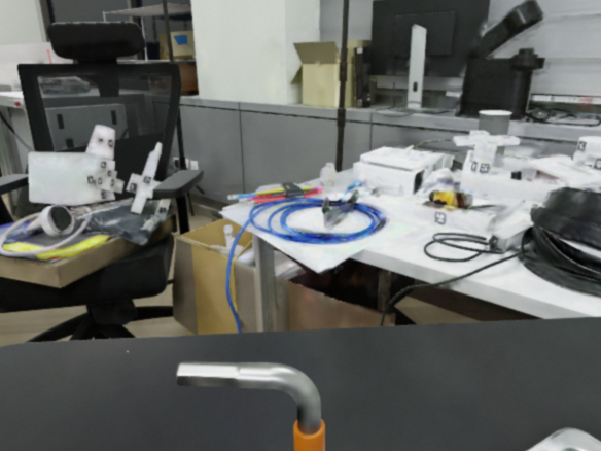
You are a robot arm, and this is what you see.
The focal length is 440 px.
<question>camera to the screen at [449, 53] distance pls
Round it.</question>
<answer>182 cm</answer>
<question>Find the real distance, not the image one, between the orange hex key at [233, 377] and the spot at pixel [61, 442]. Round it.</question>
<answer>26 cm</answer>
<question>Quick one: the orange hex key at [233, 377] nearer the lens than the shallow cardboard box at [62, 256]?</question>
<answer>yes</answer>
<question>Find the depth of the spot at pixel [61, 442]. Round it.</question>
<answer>30 cm</answer>
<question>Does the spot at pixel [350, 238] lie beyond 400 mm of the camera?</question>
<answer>yes</answer>
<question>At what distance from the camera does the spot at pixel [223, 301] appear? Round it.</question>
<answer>126 cm</answer>
